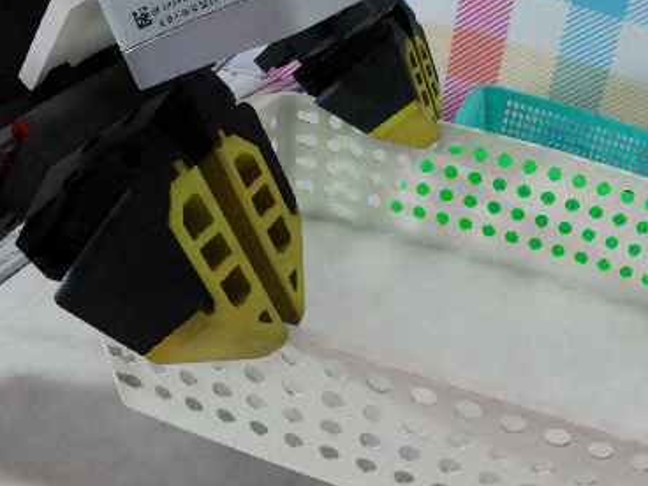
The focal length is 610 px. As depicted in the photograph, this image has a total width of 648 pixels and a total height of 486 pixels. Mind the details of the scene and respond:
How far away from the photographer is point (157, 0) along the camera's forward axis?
0.355 feet

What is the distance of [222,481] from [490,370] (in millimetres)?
212

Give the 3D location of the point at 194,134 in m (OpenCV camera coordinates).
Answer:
(-0.036, -0.031, 0.168)

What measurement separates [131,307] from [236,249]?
3.3cm

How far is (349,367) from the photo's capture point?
0.617 feet

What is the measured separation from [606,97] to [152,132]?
3.041 ft

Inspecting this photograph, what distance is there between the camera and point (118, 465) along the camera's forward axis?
396 millimetres

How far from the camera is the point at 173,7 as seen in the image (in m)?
0.108

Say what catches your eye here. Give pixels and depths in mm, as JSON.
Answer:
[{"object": "white plastic basket", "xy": [508, 418], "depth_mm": 264}, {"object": "teal plastic basket", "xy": [476, 110], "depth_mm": 793}]

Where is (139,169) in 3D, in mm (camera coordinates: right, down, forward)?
(-45, -19, 145)

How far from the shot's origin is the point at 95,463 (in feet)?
1.296

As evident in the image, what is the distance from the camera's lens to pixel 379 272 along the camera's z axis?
0.355m

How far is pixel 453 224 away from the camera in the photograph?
0.371 meters

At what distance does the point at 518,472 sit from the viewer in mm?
185
